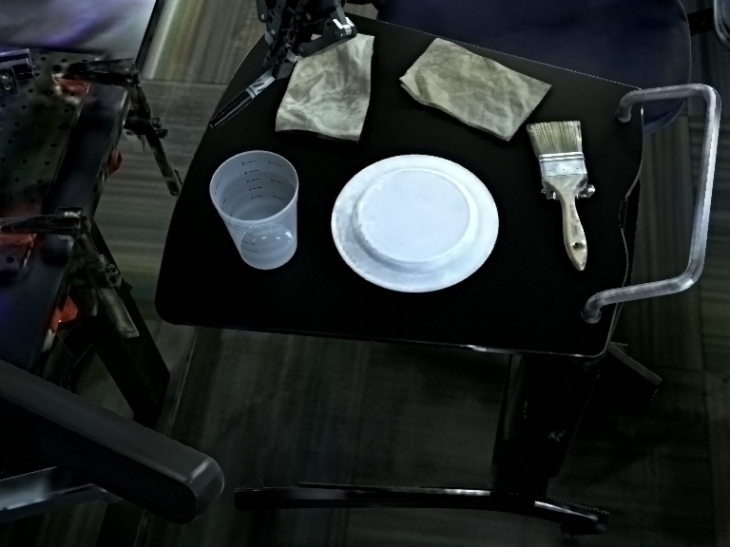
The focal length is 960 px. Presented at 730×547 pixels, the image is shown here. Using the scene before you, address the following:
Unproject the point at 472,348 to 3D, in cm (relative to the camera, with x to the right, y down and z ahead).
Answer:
(11.4, 7.9, 101.5)

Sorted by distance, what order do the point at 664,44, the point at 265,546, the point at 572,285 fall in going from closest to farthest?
the point at 572,285 < the point at 664,44 < the point at 265,546

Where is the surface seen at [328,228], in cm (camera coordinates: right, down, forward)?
(-4.2, -5.2, 110.0)

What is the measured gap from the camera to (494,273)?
105.9cm

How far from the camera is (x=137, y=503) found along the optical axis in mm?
526

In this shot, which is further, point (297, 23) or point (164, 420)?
point (164, 420)

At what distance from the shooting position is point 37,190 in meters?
1.036

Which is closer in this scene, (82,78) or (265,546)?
(82,78)

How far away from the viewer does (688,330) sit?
70.34 inches

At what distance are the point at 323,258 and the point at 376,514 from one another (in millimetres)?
700

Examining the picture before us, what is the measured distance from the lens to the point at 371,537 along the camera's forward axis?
1.610 metres

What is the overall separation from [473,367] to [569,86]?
27.63 inches

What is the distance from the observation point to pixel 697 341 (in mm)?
1775

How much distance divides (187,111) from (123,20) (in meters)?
0.946

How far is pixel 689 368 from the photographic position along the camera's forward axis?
174.6 cm

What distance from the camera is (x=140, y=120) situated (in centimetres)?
115.6

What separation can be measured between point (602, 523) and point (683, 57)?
2.428 ft
